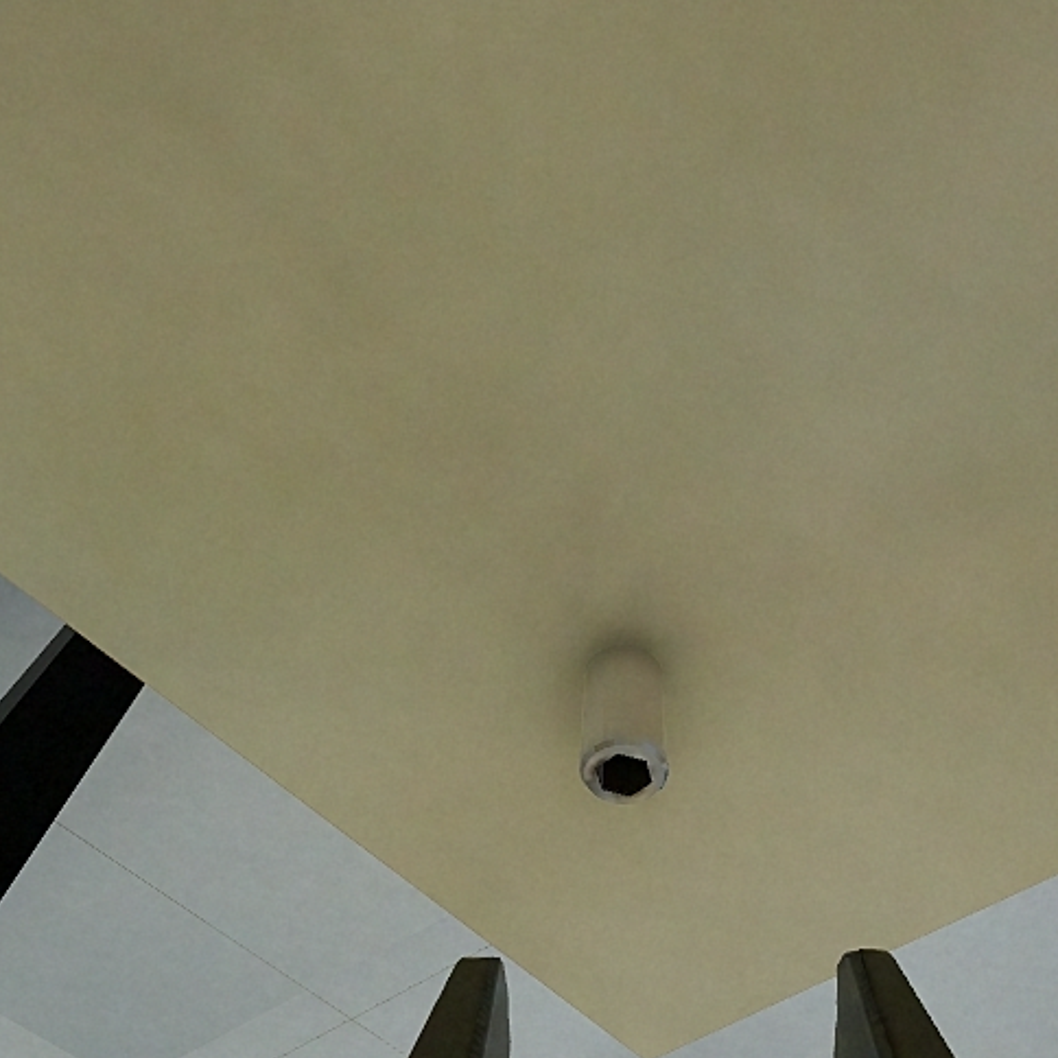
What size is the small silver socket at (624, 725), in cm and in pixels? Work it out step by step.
Physical span ≈ 2.4 cm
Endpoints: (624, 644), (624, 804)
Span in the image = 804 - 644 = 160 px
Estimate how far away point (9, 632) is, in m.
1.049
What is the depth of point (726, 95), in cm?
10.9
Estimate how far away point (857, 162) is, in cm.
11.3
